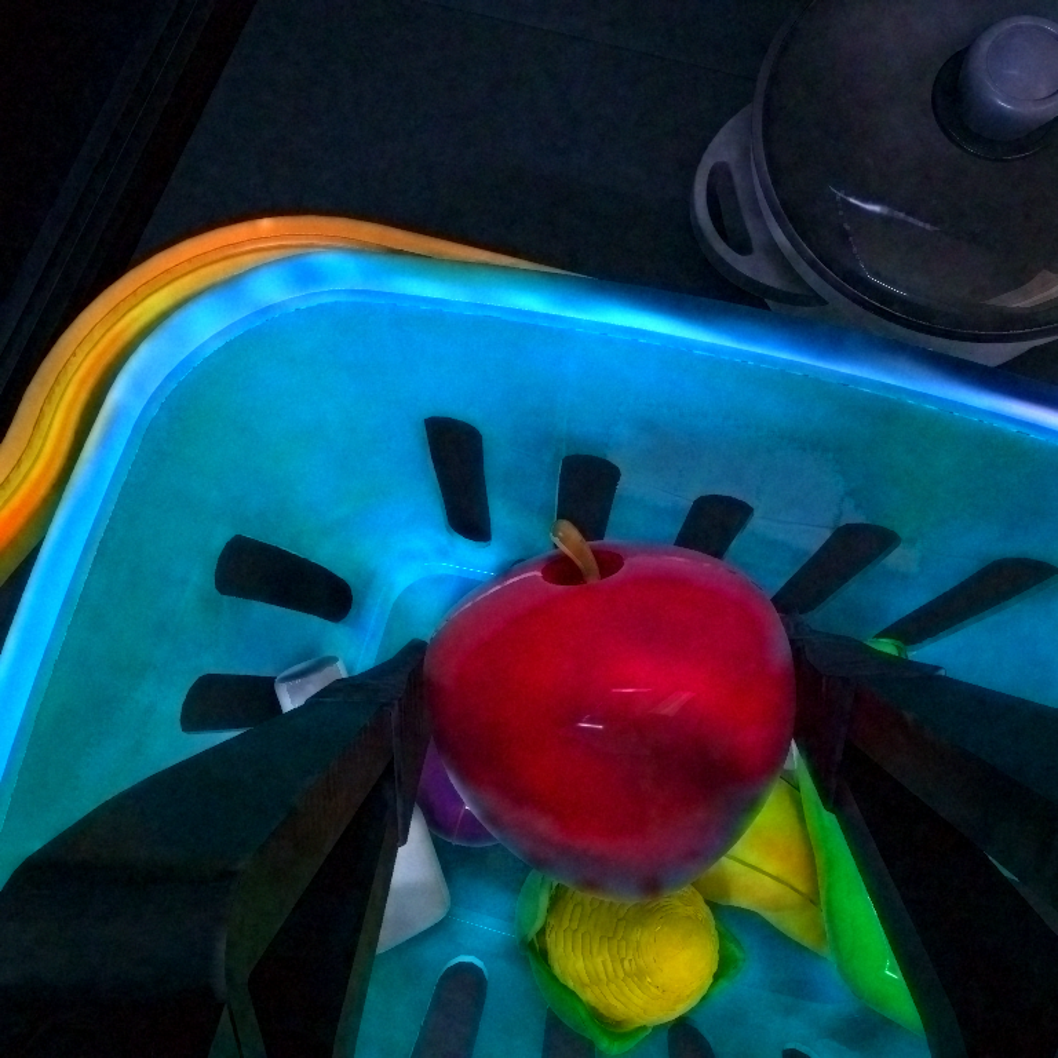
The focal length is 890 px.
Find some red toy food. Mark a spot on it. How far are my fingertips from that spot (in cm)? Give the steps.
Where the fingertips would meet: at (597, 646), depth ≈ 15.2 cm
Red toy food: at (621, 729), depth ≈ 11.1 cm
Forward = object depth - fingertip depth = 11.1 - 15.2 = -4.1 cm
Right of the fingertips ≈ 0.0 cm
Down from the fingertips ≈ 0.5 cm
Distance = √(forward² + right² + down²) = √((-4.1)² + 0.0² + 0.5²) = 4.1 cm
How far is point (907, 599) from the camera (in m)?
0.227
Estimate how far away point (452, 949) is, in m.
0.255
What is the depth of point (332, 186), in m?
0.304
